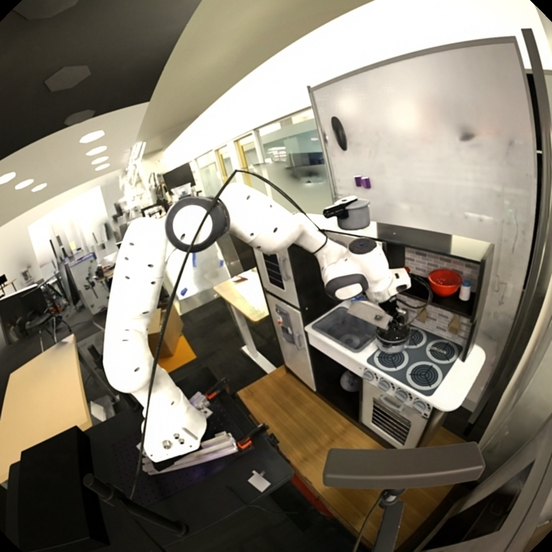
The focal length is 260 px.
Q: What is the depth value of the grey door at pixel (291, 342)?
a) 185.1 cm b) 74.4 cm c) 117.4 cm
A: c
Q: distance from camera to the grey pan at pixel (345, 219)?
a) 82.1 cm b) 39.8 cm
A: a
Q: i need the depth for the bowl at pixel (445, 282)
a) 124.2 cm b) 68.4 cm
A: b
Q: What's the distance to the spot at (399, 340) from the camera position?
a) 36.6 cm b) 18.0 cm c) 151.2 cm d) 74.4 cm
A: d
Q: camera distance: the spot at (396, 352) less than the spot at (127, 239)?
a) Yes b) No
A: b
Q: What's the camera's distance to the spot at (295, 236)?
a) 56.4 cm b) 28.6 cm
A: a
